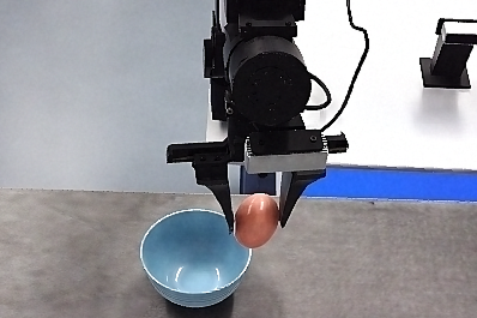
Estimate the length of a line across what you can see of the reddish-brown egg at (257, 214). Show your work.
True span: about 5.4 cm
Edge pixels: (257, 193), (257, 248)
Apparent span = 248 - 193 = 55 px
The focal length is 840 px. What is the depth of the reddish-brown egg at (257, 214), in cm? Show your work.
Distance from the camera = focal length * true span / apparent span = 840 * 5.4 / 55 = 82.5 cm
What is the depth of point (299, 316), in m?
0.911
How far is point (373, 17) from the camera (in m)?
1.262
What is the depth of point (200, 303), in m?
0.873
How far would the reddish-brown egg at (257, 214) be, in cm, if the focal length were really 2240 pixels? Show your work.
Distance from the camera = focal length * true span / apparent span = 2240 * 5.4 / 55 = 219.9 cm
